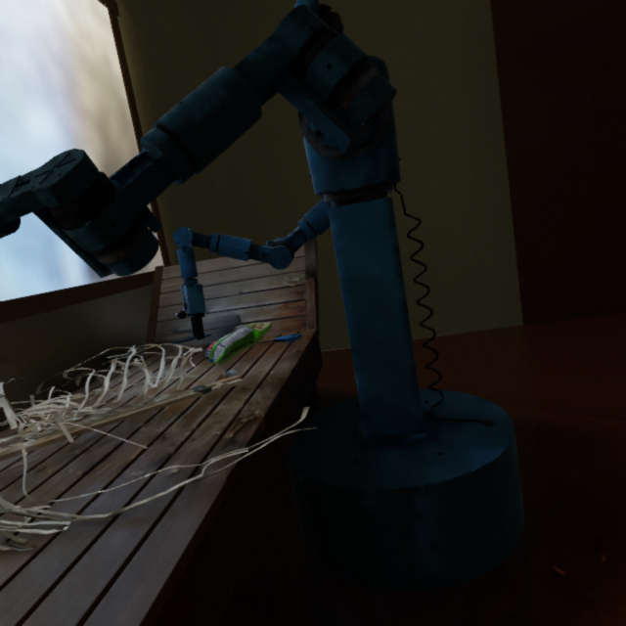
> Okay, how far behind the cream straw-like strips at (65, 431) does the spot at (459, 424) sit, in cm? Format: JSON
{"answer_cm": 52.7}
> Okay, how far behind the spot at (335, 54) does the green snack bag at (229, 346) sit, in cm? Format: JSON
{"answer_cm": 58.6}
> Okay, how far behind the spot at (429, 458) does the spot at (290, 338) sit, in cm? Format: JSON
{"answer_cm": 38.9}
